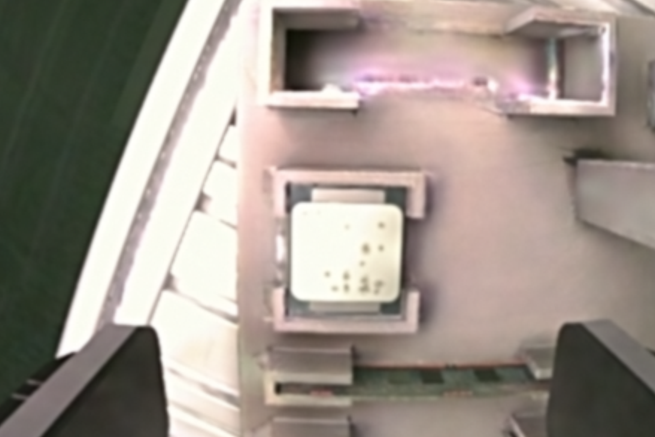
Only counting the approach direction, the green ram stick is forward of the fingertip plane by 12.8 centimeters.
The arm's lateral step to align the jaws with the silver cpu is 0.9 centimeters left.
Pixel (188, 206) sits 17.3 centimeters from the gripper's fingertips.
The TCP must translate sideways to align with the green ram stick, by 5.9 centimeters right.
